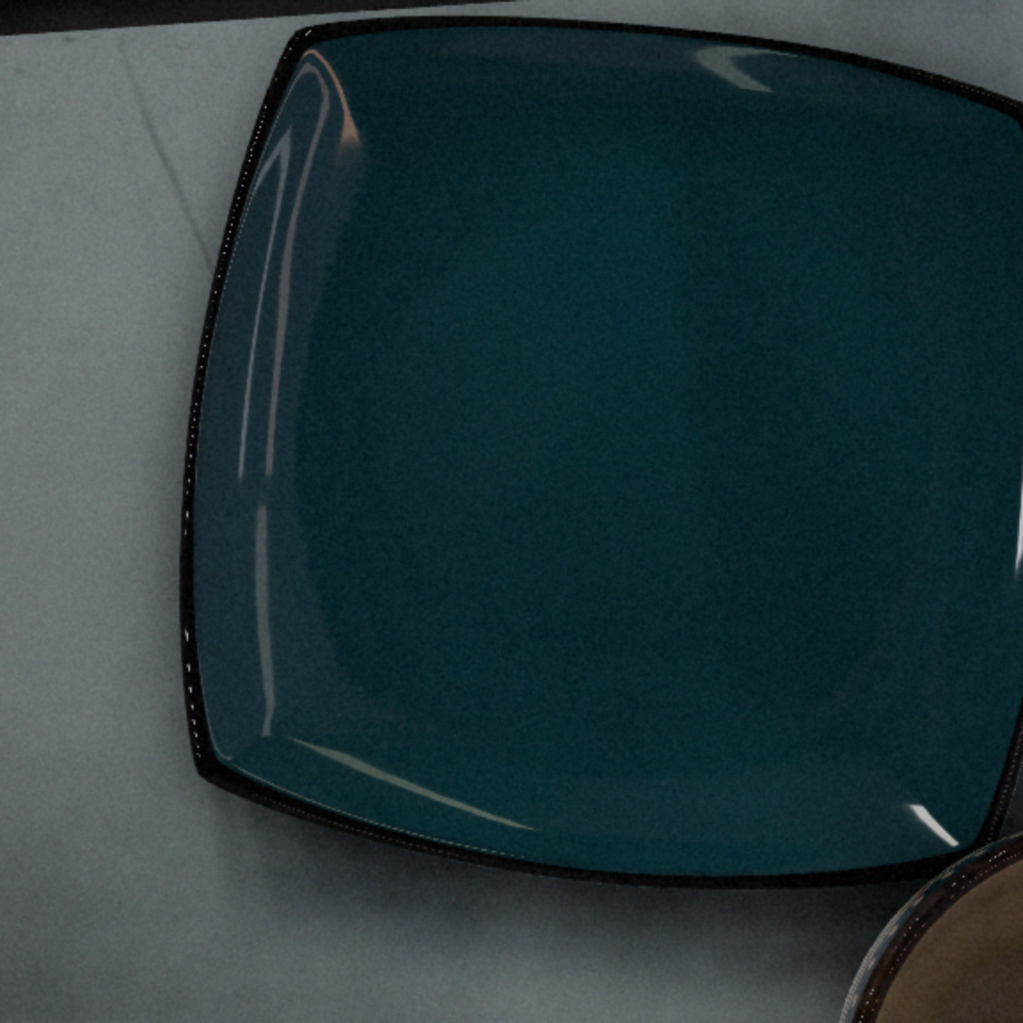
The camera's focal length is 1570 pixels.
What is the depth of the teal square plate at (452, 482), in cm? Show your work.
True size ≈ 18.9 cm
Opposite edges: (584, 882), (669, 26)
Apparent size = √((669 - 584)² + (882 - 26)²) = 860 px
Distance = focal length × true size / apparent size = 1570 × 18.9 / 860 = 34.5 cm
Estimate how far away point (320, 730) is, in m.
0.334
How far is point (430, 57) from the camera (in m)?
0.351
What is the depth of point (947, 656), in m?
0.338
